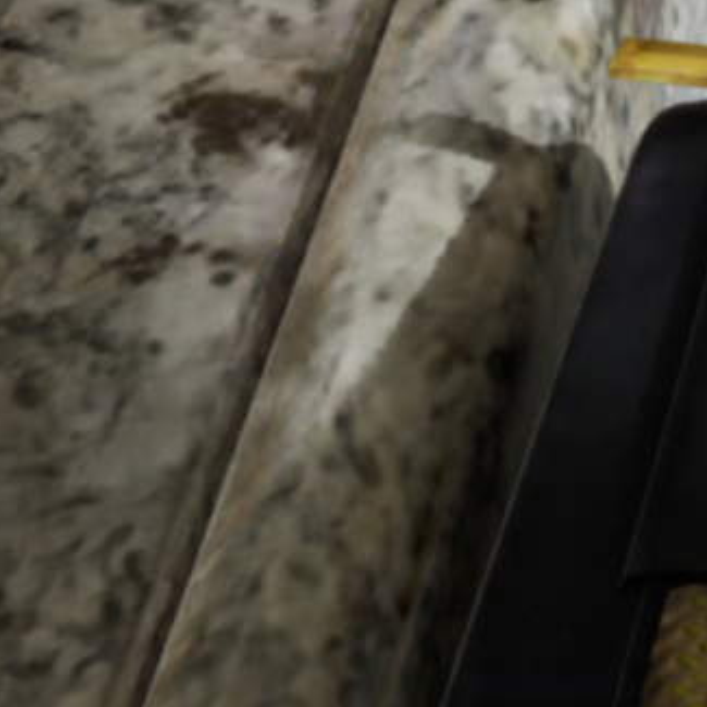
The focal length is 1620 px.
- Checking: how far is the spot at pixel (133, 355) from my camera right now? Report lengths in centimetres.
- Approx. 25.3 cm
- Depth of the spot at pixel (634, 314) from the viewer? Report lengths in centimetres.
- Approx. 18.0 cm
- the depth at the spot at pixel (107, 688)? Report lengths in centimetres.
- Approx. 21.8 cm
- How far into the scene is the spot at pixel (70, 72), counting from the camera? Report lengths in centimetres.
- Approx. 29.7 cm
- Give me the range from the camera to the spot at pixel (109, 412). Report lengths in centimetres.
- Approx. 24.7 cm
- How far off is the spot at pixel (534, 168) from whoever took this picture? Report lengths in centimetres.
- Approx. 24.5 cm
